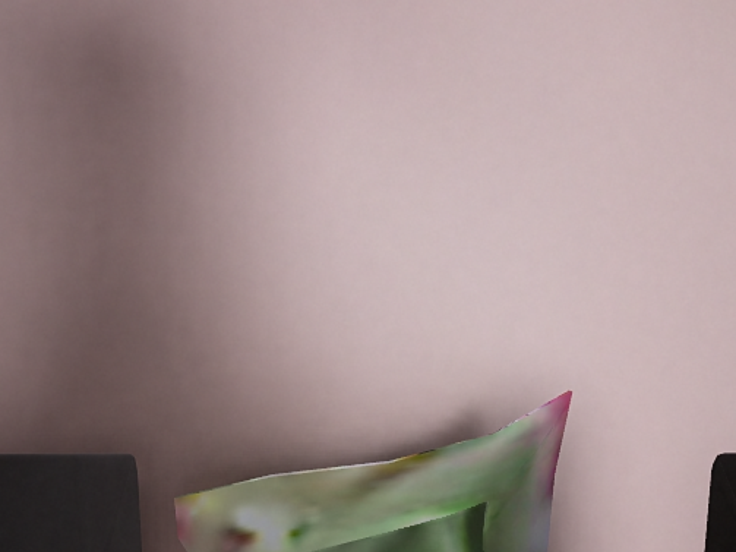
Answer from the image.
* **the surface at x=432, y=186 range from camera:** 138 mm
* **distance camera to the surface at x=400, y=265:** 131 mm
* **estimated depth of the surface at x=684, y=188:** 161 mm
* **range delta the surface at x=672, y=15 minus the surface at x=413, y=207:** 39 mm
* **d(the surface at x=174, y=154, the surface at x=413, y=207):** 35 mm
